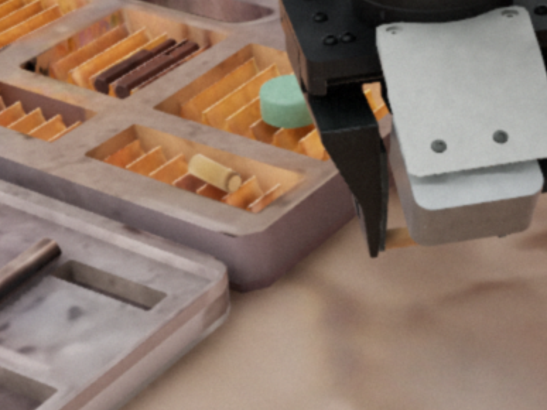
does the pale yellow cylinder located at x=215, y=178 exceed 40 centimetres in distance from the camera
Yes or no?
Yes.

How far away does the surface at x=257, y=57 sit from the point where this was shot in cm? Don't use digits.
Seventy-six centimetres.

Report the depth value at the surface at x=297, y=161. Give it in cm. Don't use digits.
Sixty-six centimetres.

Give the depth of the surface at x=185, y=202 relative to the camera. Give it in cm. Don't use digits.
Sixty-four centimetres.

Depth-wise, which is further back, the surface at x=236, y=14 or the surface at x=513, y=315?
The surface at x=236, y=14.

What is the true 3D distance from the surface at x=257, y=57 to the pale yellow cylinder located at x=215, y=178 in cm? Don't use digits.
Thirteen centimetres.

